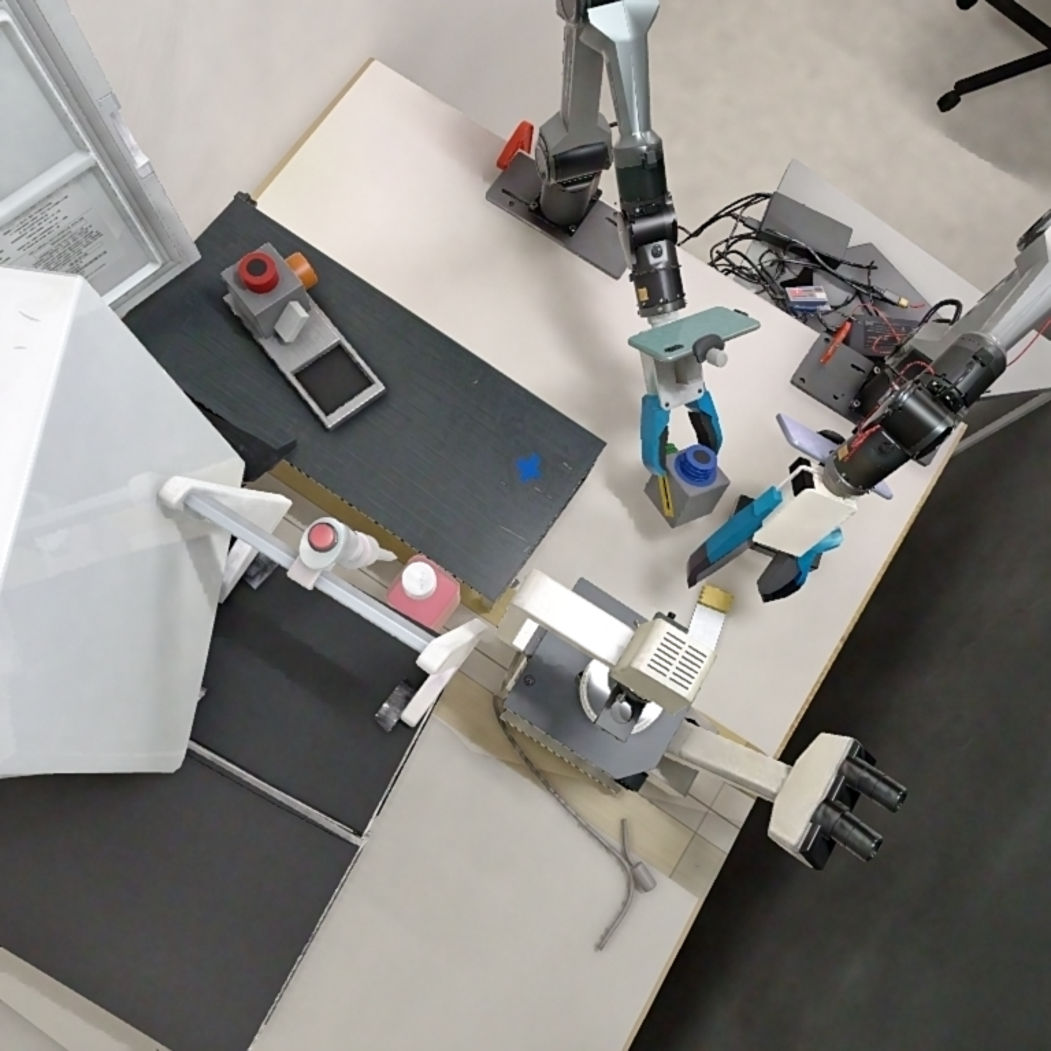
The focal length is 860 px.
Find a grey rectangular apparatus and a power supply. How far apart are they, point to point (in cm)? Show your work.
Grey rectangular apparatus: pixel (333, 386), depth ≈ 106.7 cm
Power supply: pixel (779, 215), depth ≈ 141.2 cm
Gap in the image plane ≈ 73.4 cm
Depth gap = 141.2 − 106.7 = 34.5 cm
Distance = √(gap in the image plane² + depth gap²) = √(73.4² + 34.5²) = 81.1 cm
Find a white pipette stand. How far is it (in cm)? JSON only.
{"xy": [242, 522], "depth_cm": 76.6}
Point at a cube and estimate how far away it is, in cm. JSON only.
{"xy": [689, 496], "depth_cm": 108.4}
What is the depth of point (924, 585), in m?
1.433
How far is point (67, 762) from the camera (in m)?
0.649
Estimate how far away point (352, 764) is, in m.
0.969
